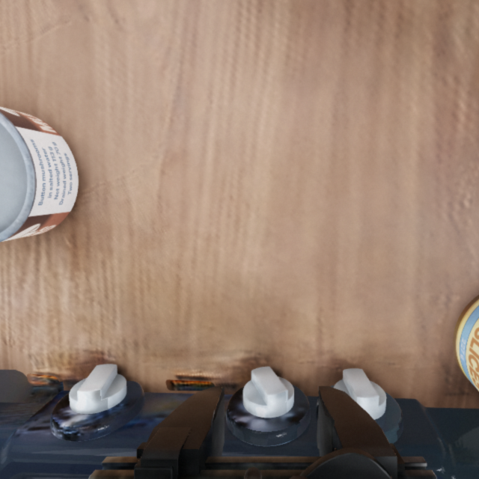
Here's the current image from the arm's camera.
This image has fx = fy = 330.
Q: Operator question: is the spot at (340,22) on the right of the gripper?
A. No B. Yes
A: B
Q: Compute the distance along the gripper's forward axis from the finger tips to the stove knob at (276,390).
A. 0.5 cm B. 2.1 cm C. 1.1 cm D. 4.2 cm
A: B
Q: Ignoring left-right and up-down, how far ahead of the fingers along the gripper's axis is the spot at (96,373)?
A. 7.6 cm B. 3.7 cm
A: B
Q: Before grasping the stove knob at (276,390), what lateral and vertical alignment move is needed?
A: 0.2 cm to the right, 0.2 cm up
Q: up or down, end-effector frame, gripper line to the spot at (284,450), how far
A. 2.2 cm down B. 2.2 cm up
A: A
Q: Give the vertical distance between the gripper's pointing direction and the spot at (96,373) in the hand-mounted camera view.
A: 0.5 cm up
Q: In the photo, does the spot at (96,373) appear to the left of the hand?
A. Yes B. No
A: A
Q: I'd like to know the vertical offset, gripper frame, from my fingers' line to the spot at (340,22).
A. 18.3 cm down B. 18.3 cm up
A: B
